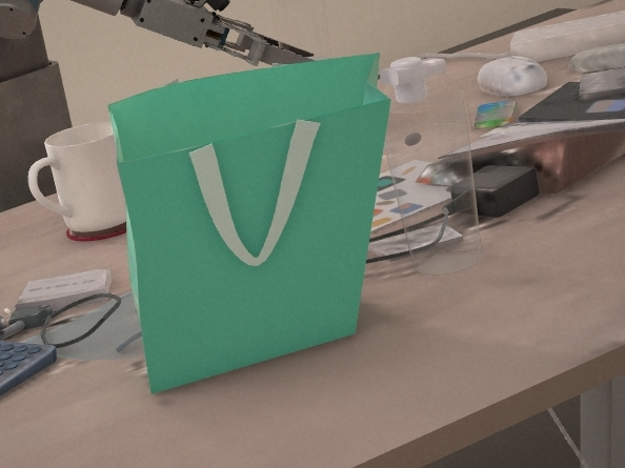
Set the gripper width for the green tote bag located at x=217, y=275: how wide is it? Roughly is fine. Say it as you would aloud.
twenty-three centimetres

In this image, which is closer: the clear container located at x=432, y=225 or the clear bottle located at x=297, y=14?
the clear container

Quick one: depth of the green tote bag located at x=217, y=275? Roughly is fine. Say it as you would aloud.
one hundred eighty-eight centimetres

